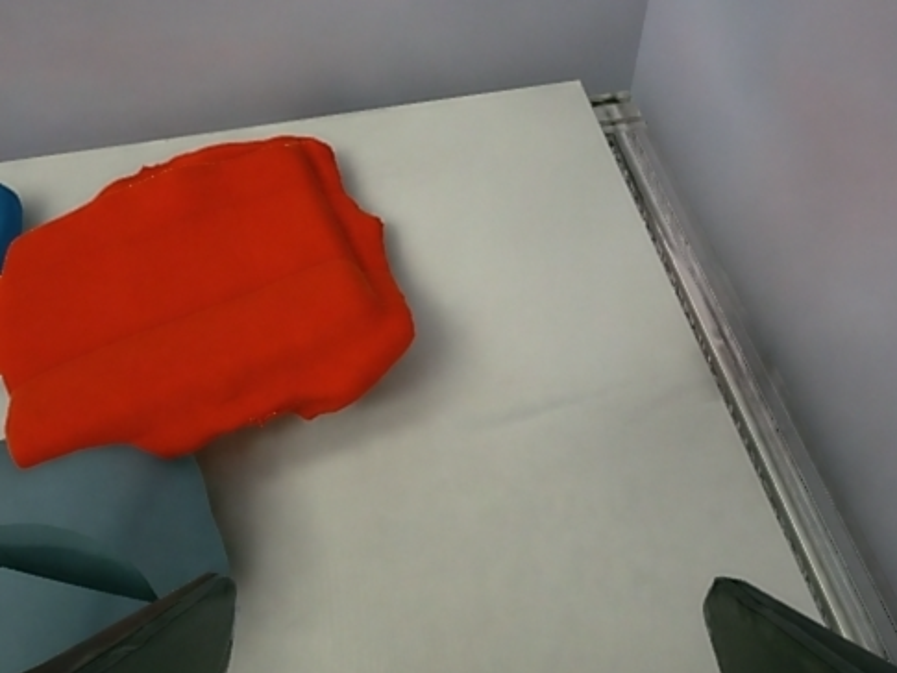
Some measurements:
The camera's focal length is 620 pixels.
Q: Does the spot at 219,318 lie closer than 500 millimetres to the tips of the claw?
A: Yes.
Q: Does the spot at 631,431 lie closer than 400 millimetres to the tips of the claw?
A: Yes.
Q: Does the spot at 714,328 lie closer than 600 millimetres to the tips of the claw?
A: Yes.
